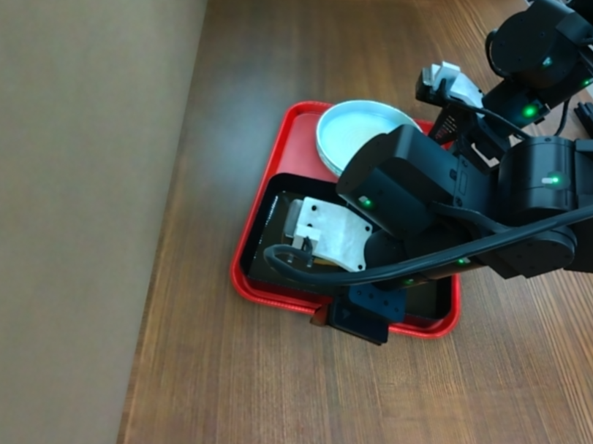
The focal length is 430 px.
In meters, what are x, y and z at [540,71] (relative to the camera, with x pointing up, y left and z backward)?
(0.138, -0.225, -0.390)

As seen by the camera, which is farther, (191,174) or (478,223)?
(191,174)

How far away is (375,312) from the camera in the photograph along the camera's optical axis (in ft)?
1.246

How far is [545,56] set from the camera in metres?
0.375

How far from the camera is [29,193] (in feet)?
0.973

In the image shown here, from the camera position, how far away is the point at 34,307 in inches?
11.91

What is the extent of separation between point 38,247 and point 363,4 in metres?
0.982

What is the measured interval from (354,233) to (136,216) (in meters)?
0.276

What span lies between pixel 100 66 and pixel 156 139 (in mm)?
189

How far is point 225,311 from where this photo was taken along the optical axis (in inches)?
21.54

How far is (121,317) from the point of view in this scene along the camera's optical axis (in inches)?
18.44

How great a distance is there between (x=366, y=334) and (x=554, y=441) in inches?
10.86

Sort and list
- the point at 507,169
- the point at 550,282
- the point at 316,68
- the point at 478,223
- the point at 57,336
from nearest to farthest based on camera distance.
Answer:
the point at 478,223 → the point at 507,169 → the point at 57,336 → the point at 550,282 → the point at 316,68

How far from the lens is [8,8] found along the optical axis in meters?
0.273

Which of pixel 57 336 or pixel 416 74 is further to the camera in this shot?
pixel 416 74

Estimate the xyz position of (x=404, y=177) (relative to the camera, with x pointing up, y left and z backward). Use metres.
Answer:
(0.029, -0.072, -0.284)

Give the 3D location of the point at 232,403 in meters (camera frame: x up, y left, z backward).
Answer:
(-0.203, 0.071, -0.482)

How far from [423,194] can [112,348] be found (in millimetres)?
349

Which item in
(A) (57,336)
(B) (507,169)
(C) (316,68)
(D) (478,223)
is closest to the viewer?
(D) (478,223)

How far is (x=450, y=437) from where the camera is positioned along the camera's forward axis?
1.542 feet

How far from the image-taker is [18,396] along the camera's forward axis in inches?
11.24

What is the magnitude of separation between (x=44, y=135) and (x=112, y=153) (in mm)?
128

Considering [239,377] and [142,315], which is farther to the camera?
[142,315]
